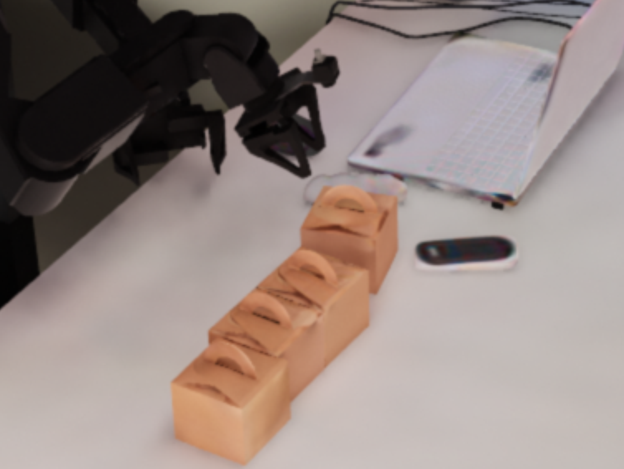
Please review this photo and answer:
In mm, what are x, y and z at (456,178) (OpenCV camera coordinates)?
(186, -73, 3148)

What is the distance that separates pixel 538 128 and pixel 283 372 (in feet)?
1.686

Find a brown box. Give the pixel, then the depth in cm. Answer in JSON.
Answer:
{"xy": [277, 330], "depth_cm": 277.8}

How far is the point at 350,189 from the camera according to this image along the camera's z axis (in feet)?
9.704

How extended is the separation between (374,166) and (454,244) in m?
0.201

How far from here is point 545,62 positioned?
132.92 inches

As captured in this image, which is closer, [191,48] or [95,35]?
[191,48]

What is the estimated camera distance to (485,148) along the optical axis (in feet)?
10.514

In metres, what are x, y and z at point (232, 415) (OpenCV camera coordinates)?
(-0.087, 0.199, 2.686)

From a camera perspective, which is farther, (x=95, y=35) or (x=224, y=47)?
(x=95, y=35)

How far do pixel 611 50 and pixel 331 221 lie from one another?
53.5 cm

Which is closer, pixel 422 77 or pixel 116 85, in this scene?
pixel 116 85

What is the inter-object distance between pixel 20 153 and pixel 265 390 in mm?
377

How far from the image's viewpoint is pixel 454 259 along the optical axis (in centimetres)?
301.1

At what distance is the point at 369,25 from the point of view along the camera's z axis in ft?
11.418

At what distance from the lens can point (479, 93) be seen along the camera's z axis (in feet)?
10.878

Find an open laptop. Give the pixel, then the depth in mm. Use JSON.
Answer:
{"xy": [512, 101], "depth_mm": 3296}

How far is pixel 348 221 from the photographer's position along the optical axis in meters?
2.952

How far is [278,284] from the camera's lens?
9.362ft
